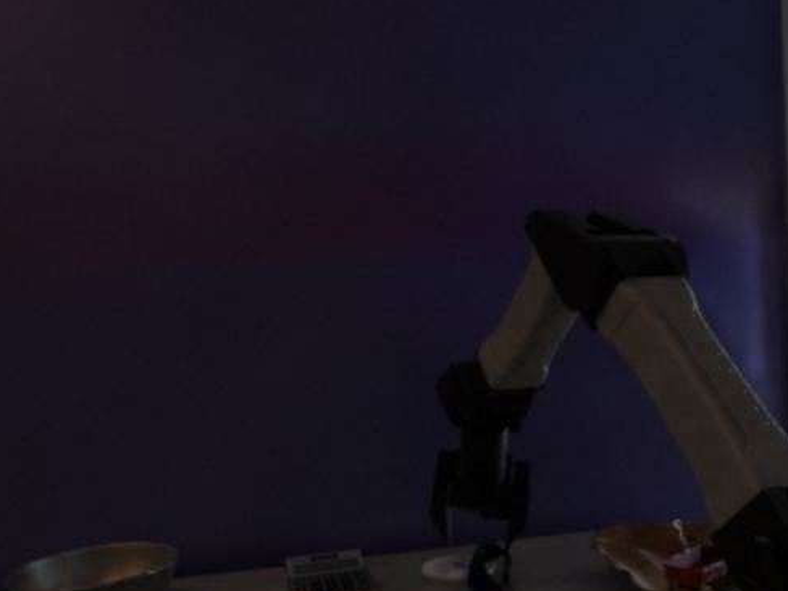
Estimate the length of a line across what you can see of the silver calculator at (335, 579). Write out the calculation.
True size: about 9.9 cm
Opposite edges: (289, 587), (371, 574)
Apparent size = sqrt((371 - 289)^2 + (587 - 574)^2) = 83 px
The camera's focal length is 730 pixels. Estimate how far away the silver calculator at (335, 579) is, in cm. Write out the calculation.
Depth = focal length * true size / apparent size = 730 * 9.9 / 83 = 87.1 cm
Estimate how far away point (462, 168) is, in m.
1.161
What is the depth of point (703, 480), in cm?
50.4
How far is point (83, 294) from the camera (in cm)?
104.0
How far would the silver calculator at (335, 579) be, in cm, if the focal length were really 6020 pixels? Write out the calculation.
Depth = focal length * true size / apparent size = 6020 * 9.9 / 83 = 718.0 cm
